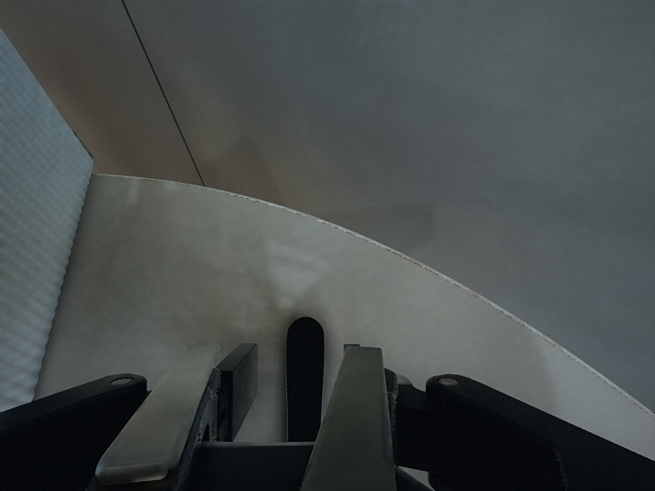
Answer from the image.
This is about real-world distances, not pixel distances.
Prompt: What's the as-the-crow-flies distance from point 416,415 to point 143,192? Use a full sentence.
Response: The distance of point 416,415 from point 143,192 is about 216 mm.

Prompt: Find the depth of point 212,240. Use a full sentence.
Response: The image puts point 212,240 at a depth of 198 mm.

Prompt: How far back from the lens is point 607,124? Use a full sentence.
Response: The z-distance from the camera to point 607,124 is 282 mm.

